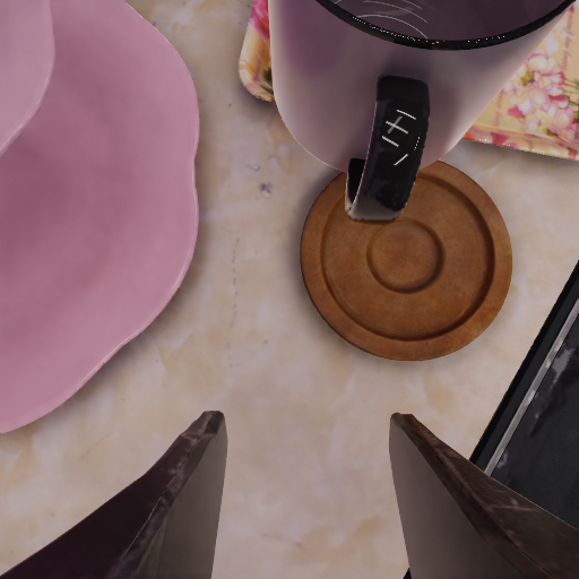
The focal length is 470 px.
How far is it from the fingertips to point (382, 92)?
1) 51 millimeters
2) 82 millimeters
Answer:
2
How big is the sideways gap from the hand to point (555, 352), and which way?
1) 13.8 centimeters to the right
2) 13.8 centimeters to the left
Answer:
1
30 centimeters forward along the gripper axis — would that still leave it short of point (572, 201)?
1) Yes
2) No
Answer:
2
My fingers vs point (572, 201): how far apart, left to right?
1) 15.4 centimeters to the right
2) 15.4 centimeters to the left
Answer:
1
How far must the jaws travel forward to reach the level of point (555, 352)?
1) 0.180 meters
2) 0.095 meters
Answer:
2
